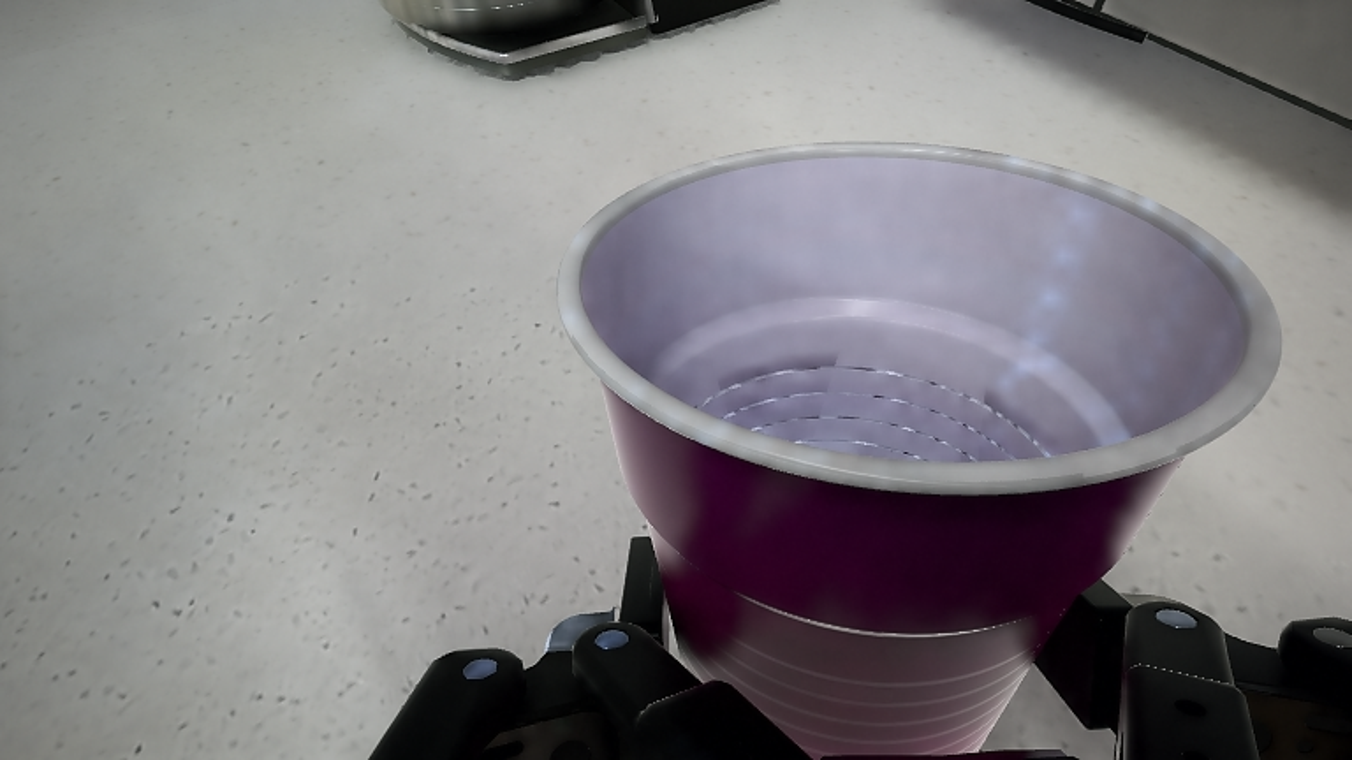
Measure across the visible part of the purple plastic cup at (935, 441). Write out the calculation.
Physical size ~ 8.8 cm
Edge pixels: (627, 192), (1103, 576)
Size in the image = sqrt((1103 - 627)**2 + (576 - 192)**2) = 612 px
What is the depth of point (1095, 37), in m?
0.43
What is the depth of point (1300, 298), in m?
0.29
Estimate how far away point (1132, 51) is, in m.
0.42
